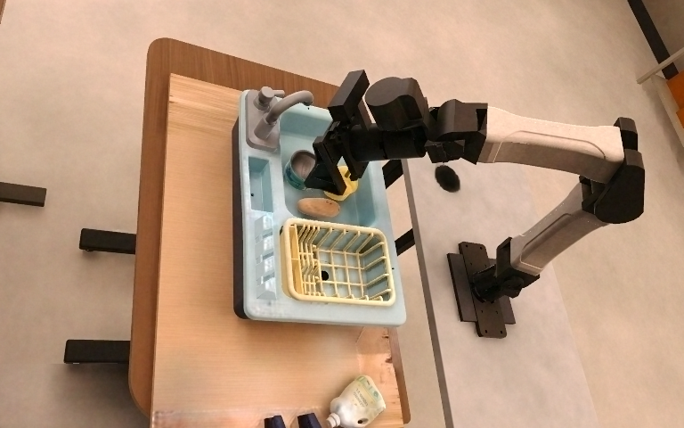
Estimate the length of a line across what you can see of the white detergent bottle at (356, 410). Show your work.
Actual size ≈ 6.0 cm
Opposite edges: (341, 393), (369, 423)
Apparent size = sqrt((369 - 341)^2 + (423 - 393)^2) = 41 px
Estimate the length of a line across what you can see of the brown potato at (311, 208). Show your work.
Actual size ≈ 7.4 cm
Opposite edges: (297, 208), (339, 208)
Apparent size = 339 - 297 = 42 px
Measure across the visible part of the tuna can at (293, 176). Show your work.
Actual size ≈ 5.3 cm
Opposite edges: (285, 165), (303, 190)
Apparent size = sqrt((303 - 285)^2 + (190 - 165)^2) = 31 px
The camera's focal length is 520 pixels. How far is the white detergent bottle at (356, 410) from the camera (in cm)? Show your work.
Depth = focal length * actual size / apparent size = 520 * 6.0 / 41 = 76.1 cm
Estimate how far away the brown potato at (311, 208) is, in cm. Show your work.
Depth = focal length * actual size / apparent size = 520 * 7.4 / 42 = 91.6 cm
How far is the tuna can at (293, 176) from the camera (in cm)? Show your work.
Depth = focal length * actual size / apparent size = 520 * 5.3 / 31 = 88.9 cm
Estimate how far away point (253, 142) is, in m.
0.820
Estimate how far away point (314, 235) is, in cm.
82.5
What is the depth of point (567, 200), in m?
0.822
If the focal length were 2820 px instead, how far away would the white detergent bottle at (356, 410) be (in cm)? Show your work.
Depth = focal length * actual size / apparent size = 2820 * 6.0 / 41 = 412.7 cm
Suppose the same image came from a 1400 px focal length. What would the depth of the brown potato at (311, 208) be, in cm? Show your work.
Depth = focal length * actual size / apparent size = 1400 * 7.4 / 42 = 246.7 cm
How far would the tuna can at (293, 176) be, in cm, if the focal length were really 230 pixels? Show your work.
Depth = focal length * actual size / apparent size = 230 * 5.3 / 31 = 39.3 cm
